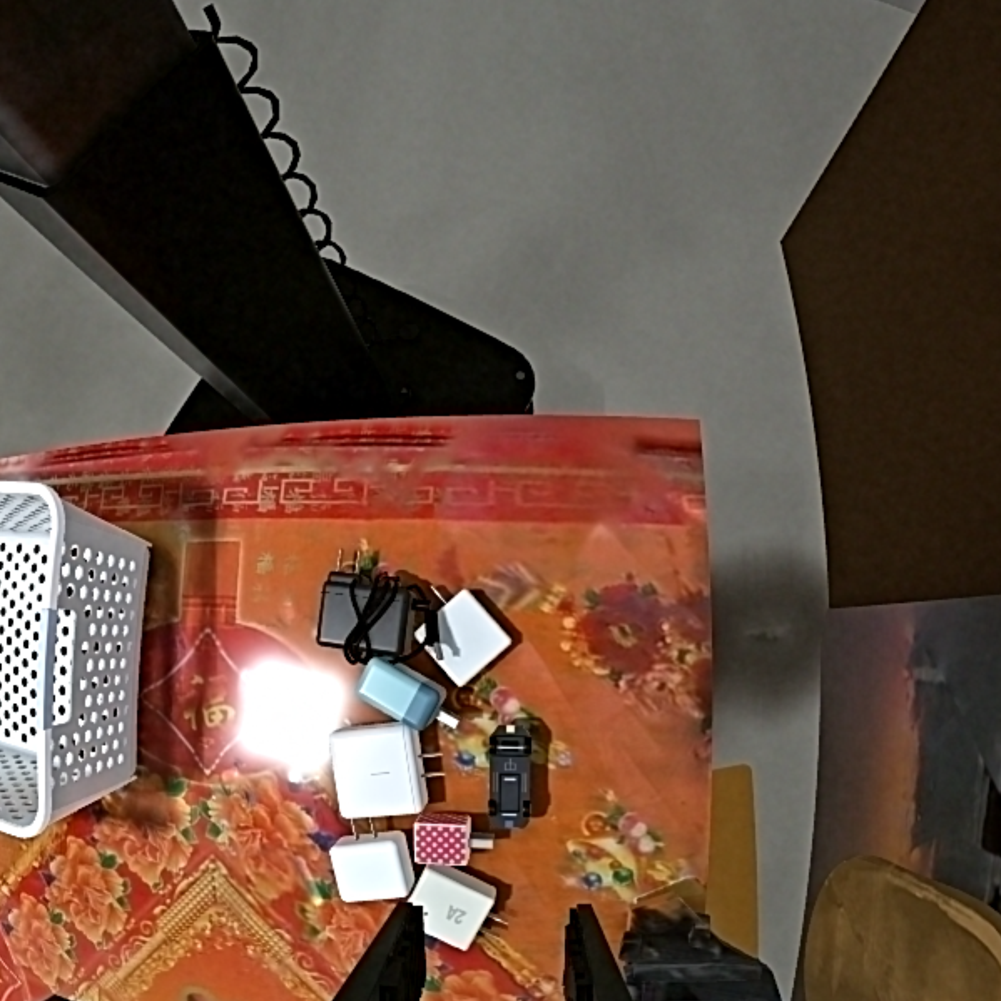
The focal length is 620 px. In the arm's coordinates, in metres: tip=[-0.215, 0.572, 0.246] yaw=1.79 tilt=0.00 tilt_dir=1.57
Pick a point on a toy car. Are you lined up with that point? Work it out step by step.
Toy car: at (502, 752)
Going straight down, the gripper lands at: (509, 784)
Error right in the picture ≈ -0.005 m
Error up in the picture ≈ 0.021 m
Picture right, in the arm's axes = (cos(yaw), sin(yaw)) = (cos(1.79), sin(1.79)) = (-0.217, 0.976)
Picture up, in the arm's axes = (-sin(yaw), cos(yaw)) = (-0.976, -0.217)
Move = error right × picture right + error up × picture up = -0.005 × (-0.217, 0.976) + 0.021 × (-0.976, -0.217) = (-0.019, -0.009) m
New position = tip + move = (-0.215, 0.572) + (-0.019, -0.009) = (-0.234, 0.563) m
Distance to move = √((-0.019)² + (-0.009)²) = 0.021 m
Lined up (within 0.02 m)? 0.021 ≥ 0.02, so no
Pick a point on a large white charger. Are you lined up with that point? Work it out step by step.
Large white charger: at (360, 754)
Going straight down, the gripper lands at: (509, 784)
Error right in the picture ≈ -0.092 m
Error up in the picture ≈ 0.018 m
Picture right, in the arm's axes = (cos(yaw), sin(yaw)) = (cos(1.79), sin(1.79)) = (-0.217, 0.976)
Picture up, in the arm's axes = (-sin(yaw), cos(yaw)) = (-0.976, -0.217)
Move = error right × picture right + error up × picture up = -0.092 × (-0.217, 0.976) + 0.018 × (-0.976, -0.217) = (0.002, -0.094) m
New position = tip + move = (-0.215, 0.572) + (0.002, -0.094) = (-0.213, 0.478) m
Distance to move = √(0.002² + (-0.094)²) = 0.094 m
Lined up (within 0.02 m)? 0.094 ≥ 0.02, so no
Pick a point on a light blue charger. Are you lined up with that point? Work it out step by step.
Light blue charger: at (378, 680)
Going straight down, the gripper lands at: (509, 784)
Error right in the picture ≈ -0.077 m
Error up in the picture ≈ 0.064 m
Picture right, in the arm's axes = (cos(yaw), sin(yaw)) = (cos(1.79), sin(1.79)) = (-0.217, 0.976)
Picture up, in the arm's axes = (-sin(yaw), cos(yaw)) = (-0.976, -0.217)
Move = error right × picture right + error up × picture up = -0.077 × (-0.217, 0.976) + 0.064 × (-0.976, -0.217) = (-0.046, -0.089) m
New position = tip + move = (-0.215, 0.572) + (-0.046, -0.089) = (-0.261, 0.483) m
Distance to move = √((-0.046)² + (-0.089)²) = 0.100 m
Lined up (within 0.02 m)? 0.100 ≥ 0.02, so no
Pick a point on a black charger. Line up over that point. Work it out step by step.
Black charger: at (333, 629)
Going straight down, the gripper lands at: (509, 784)
Error right in the picture ≈ -0.109 m
Error up in the picture ≈ 0.095 m
Picture right, in the arm's axes = (cos(yaw), sin(yaw)) = (cos(1.79), sin(1.79)) = (-0.217, 0.976)
Picture up, in the arm's axes = (-sin(yaw), cos(yaw)) = (-0.976, -0.217)
Move = error right × picture right + error up × picture up = -0.109 × (-0.217, 0.976) + 0.095 × (-0.976, -0.217) = (-0.069, -0.127) m
New position = tip + move = (-0.215, 0.572) + (-0.069, -0.127) = (-0.284, 0.445) m
Distance to move = √((-0.069)² + (-0.127)²) = 0.145 m
Lined up before moving (within 0.02 m)? 0.145 ≥ 0.02, so no
